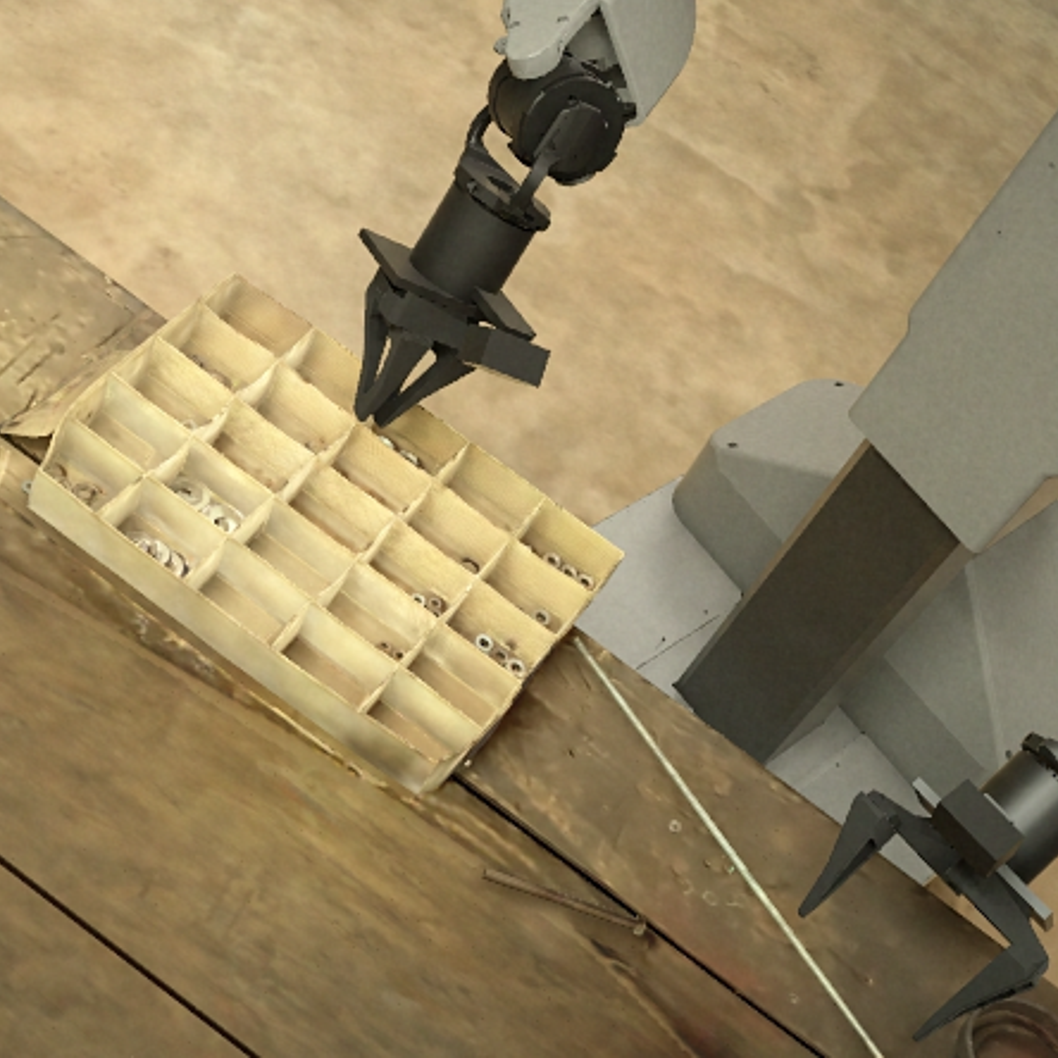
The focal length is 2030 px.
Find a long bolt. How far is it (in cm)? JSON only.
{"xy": [561, 899], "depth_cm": 119.8}
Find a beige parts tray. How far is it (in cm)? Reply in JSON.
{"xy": [308, 642], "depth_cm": 124.0}
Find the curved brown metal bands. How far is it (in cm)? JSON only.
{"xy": [1047, 1016], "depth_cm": 125.7}
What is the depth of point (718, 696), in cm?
202.1
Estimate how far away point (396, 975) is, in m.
1.14
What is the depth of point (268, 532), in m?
1.27
